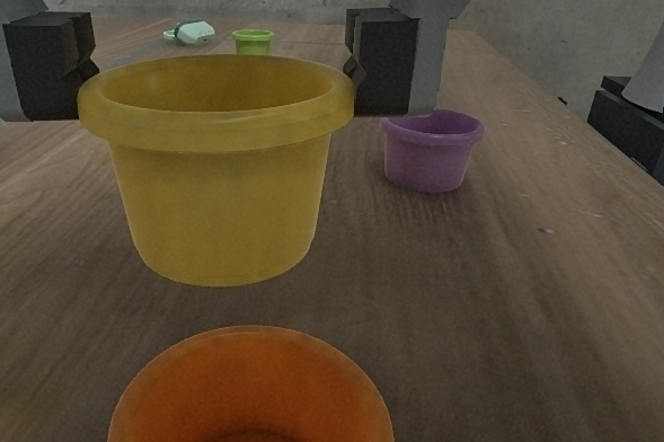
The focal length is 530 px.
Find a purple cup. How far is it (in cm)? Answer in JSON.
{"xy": [421, 165], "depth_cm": 29.6}
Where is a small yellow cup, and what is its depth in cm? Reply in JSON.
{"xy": [241, 211], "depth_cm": 9.0}
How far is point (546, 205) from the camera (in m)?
0.291
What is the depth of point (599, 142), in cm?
38.8
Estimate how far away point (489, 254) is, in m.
0.244
